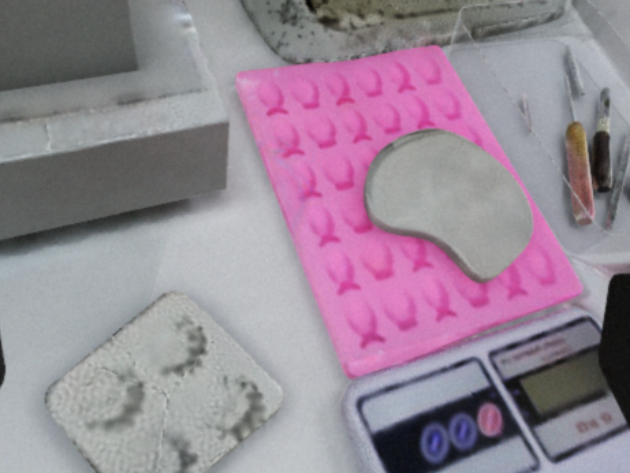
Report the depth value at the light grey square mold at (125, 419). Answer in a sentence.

I'd estimate 248 millimeters.

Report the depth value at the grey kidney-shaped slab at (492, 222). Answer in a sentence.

I'd estimate 318 millimeters.

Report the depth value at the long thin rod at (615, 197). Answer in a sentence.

I'd estimate 350 millimeters.

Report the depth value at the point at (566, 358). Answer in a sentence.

I'd estimate 290 millimeters.

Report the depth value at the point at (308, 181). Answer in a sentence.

I'd estimate 325 millimeters.

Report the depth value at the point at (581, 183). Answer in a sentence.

I'd estimate 342 millimeters.

